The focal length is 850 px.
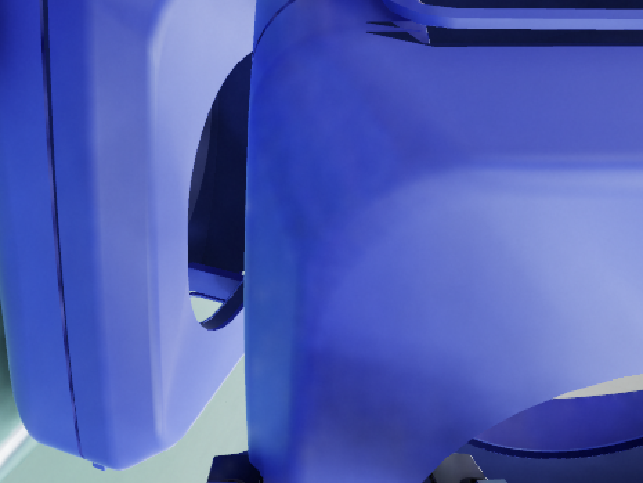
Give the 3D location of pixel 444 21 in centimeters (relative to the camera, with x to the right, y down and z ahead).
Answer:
(1.7, -3.1, 11.9)

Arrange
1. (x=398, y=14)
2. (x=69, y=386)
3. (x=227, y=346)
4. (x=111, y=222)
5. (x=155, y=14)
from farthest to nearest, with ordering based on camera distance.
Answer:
(x=227, y=346) → (x=69, y=386) → (x=111, y=222) → (x=155, y=14) → (x=398, y=14)

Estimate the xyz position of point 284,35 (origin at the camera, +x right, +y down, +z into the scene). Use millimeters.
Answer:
(-6, -31, 128)

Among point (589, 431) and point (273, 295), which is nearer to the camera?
point (273, 295)

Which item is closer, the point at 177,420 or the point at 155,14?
the point at 155,14

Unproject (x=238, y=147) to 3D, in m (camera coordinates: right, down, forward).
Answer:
(-0.046, -0.052, 0.470)

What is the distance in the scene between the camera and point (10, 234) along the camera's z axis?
0.315 m

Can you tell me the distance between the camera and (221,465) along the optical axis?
18.8 cm

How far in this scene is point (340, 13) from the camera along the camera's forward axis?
12.5 cm

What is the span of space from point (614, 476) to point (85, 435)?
8.20 inches

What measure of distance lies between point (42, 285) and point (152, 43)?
0.352 feet

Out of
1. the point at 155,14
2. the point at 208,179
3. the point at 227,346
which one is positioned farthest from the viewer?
the point at 208,179

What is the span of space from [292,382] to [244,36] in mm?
215

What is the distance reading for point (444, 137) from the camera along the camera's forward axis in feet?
0.382

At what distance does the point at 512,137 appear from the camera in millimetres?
117

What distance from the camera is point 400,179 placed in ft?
0.385

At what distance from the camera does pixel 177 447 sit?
0.658m

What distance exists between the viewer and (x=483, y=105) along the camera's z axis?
4.64 inches

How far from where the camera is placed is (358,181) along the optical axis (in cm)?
11.9

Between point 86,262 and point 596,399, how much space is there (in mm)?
185

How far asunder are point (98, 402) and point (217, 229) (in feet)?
0.575

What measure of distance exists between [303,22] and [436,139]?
2.8 cm

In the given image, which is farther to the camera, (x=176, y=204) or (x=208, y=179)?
(x=208, y=179)
